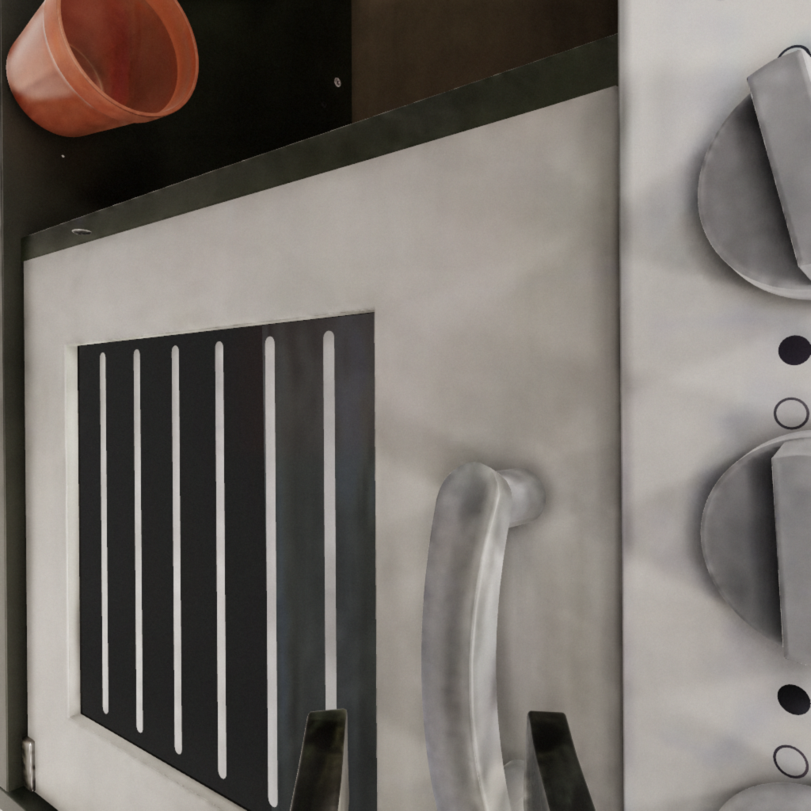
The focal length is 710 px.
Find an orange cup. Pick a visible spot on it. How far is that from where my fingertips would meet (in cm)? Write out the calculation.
Where the fingertips would meet: at (433, 753), depth ≈ 13.6 cm
Orange cup: at (62, 70), depth ≈ 33.5 cm
Ahead = object depth - fingertip depth = 33.5 - 13.6 = 19.9 cm
Right of the fingertips ≈ -16.7 cm
Down from the fingertips ≈ -22.5 cm
Distance = √(ahead² + right² + down²) = √(19.9² + (-16.7)² + (-22.5)²) = 34.4 cm
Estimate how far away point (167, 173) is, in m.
0.457
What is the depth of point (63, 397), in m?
0.356
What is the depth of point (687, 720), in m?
0.158
